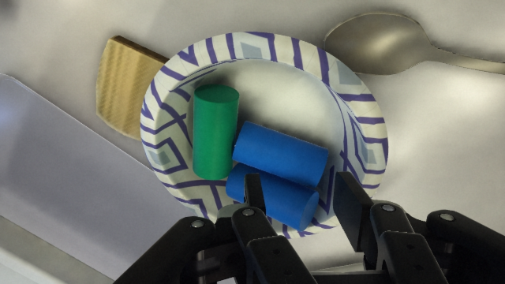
The silver spoon at 357,34, left of the hand or right of it?
=> right
Which is closer to your fingertips, the point at 368,63 or the blue block at 252,143?
=> the blue block at 252,143
Please give the horizontal and the vertical move that line up the jaws with the green cylinder at 211,106. Measure in mm.
=> left by 44 mm; up by 33 mm
How far does the point at 114,49 sit to either side of the jaws, in mm?
=> left by 108 mm
distance gripper fingertips→the point at 306,15, in mm?
=> 100 mm
